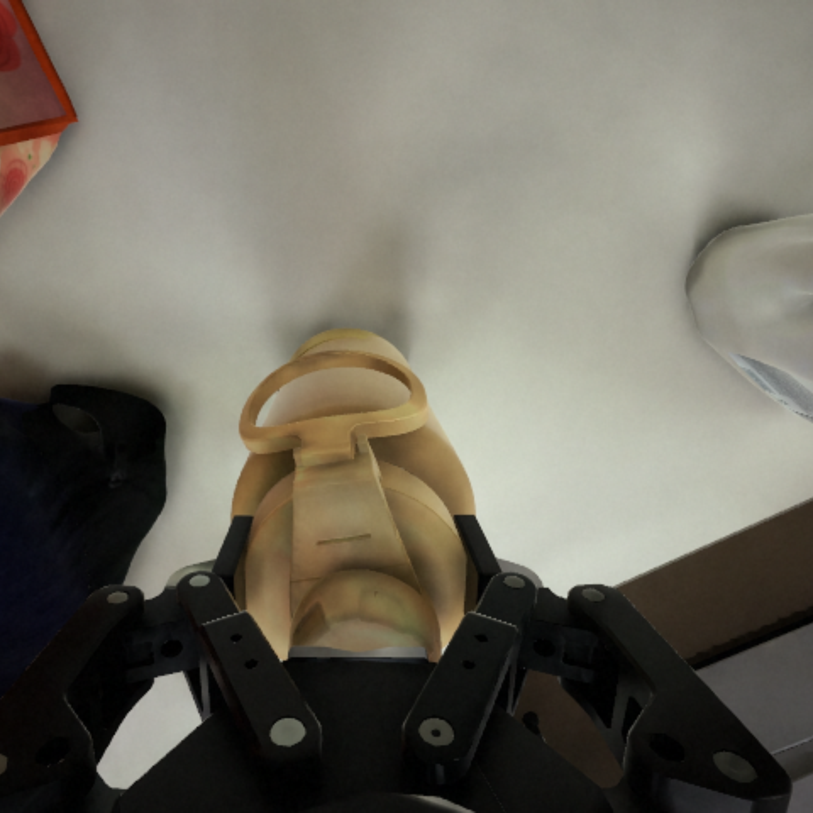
(1) For alignment with the black cloth located at (114, 461), is a rightward move of the end effector required? Return a boolean.
Solution: False
(2) Is the black cloth located at (114, 461) still farther away than 0.4 metres along the line the tool tip is pointing? Return a boolean.
Solution: False
